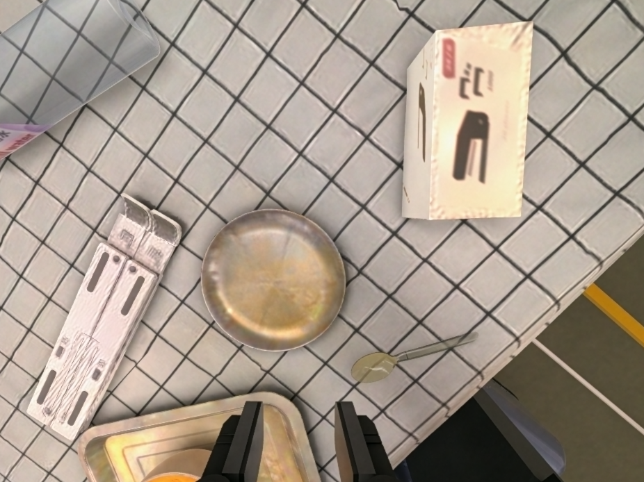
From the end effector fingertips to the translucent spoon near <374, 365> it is 193 millimeters.
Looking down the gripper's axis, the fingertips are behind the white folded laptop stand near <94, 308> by 176 millimeters.
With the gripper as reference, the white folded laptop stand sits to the left.
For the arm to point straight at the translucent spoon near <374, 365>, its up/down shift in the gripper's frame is 59 millimeters down.
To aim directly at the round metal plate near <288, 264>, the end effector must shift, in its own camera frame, up.
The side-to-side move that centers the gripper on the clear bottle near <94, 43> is 152 millimeters to the left.
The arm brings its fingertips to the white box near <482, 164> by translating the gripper 127 millimeters to the right, 123 millimeters up and 98 millimeters forward.
